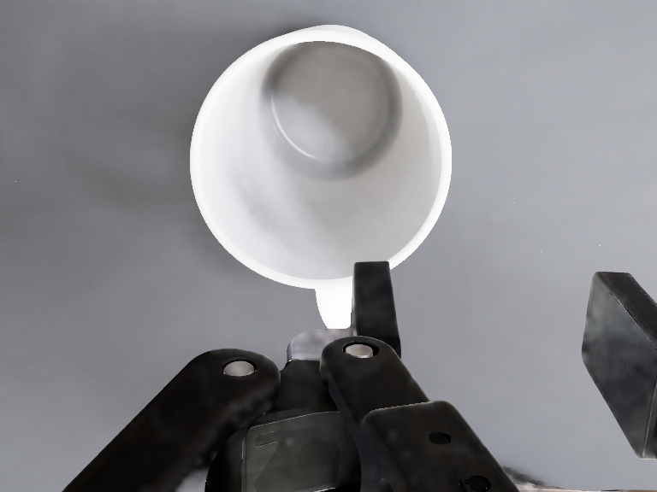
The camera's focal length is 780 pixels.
Of the white mug at pixel (365, 142) and the point at (364, 316), the shallower in depth is the point at (364, 316).
The actual distance between the point at (520, 147) and the white mug at pixel (365, 142) is close to 3 inches.
Measured in 3D, the distance from the point at (13, 91) to the point at (364, 316) is 11 inches.
The point at (64, 383) lies at roughly 17 inches from the camera.
